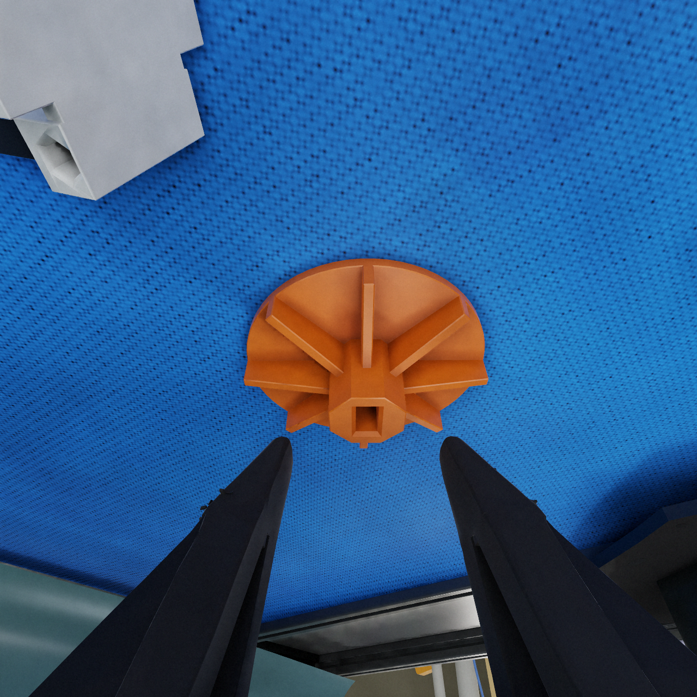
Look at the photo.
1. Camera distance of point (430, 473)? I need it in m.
About 0.203 metres
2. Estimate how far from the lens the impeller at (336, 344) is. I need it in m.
About 0.135 metres
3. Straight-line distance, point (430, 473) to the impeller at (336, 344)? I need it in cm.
About 9.8 centimetres
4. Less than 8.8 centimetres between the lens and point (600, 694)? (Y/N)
Y
